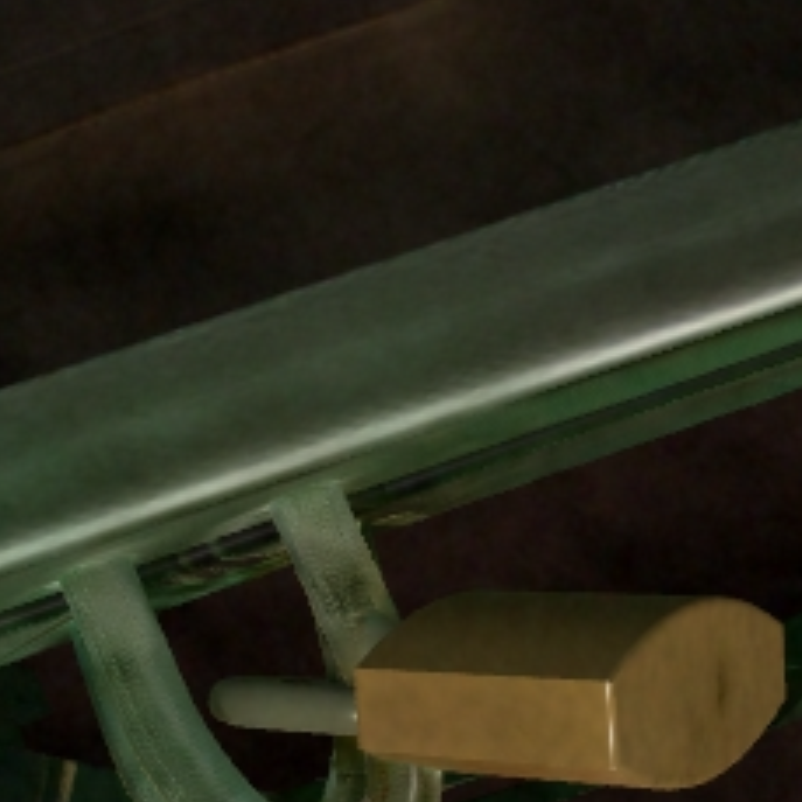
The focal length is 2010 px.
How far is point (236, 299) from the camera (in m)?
1.532
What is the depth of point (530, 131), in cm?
153.7
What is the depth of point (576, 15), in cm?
154.7
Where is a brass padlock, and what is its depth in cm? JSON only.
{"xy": [520, 653], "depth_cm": 19.0}
